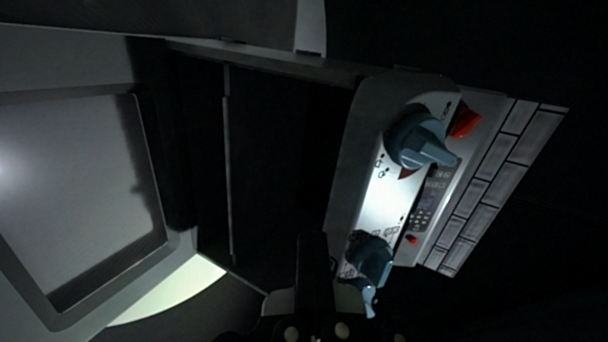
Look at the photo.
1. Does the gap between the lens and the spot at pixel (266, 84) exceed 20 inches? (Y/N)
N
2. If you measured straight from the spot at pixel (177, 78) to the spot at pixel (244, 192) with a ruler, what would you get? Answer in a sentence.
Going straight from the spot at pixel (177, 78) to the spot at pixel (244, 192) covers 7.2 inches.
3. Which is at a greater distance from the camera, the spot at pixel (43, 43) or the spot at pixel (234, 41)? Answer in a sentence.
Between the spot at pixel (234, 41) and the spot at pixel (43, 43), the one that lies farther from the camera is the spot at pixel (234, 41).
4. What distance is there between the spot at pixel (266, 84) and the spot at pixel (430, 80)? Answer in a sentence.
From the spot at pixel (266, 84) to the spot at pixel (430, 80) it is 8.3 inches.
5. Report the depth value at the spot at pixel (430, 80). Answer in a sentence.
Seen from the camera, the spot at pixel (430, 80) lies at a depth of 8.2 inches.
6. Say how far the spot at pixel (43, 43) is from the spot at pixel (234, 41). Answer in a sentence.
From the spot at pixel (43, 43) to the spot at pixel (234, 41) it is 8.9 inches.
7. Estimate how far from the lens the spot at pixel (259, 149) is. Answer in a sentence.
The z-distance from the camera to the spot at pixel (259, 149) is 14.5 inches.
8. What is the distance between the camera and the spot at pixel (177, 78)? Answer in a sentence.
The scene depth at the spot at pixel (177, 78) is 11.8 inches.
